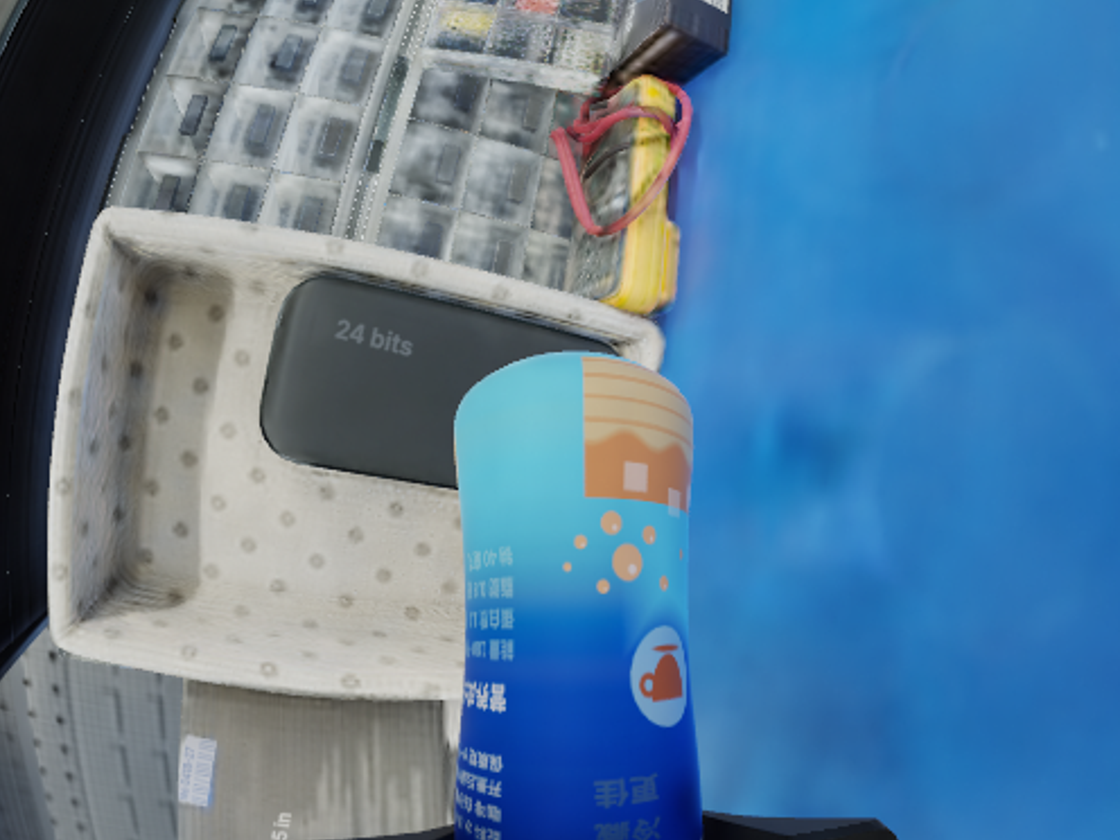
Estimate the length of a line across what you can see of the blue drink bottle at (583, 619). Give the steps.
True size ≈ 5.0 cm
Endpoints: (465, 619), (688, 619)
Apparent size = 688 − 465 = 223 px
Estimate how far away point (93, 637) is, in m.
0.250
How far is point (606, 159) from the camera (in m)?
0.368
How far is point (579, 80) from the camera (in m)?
0.370
